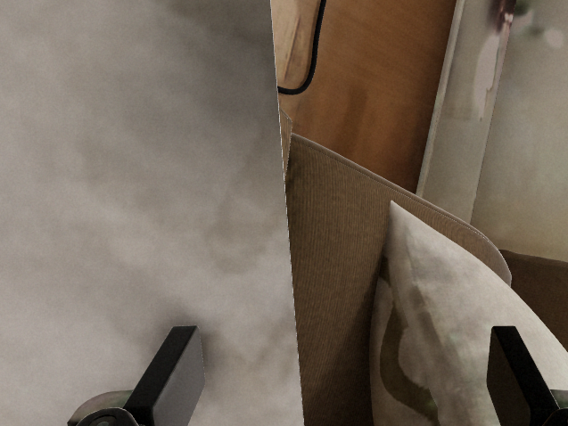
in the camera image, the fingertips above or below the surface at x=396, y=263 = below
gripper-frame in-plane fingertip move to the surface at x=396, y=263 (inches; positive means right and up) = +1.4, -3.8
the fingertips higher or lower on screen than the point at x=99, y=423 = higher
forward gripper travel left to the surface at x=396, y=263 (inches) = 10.0
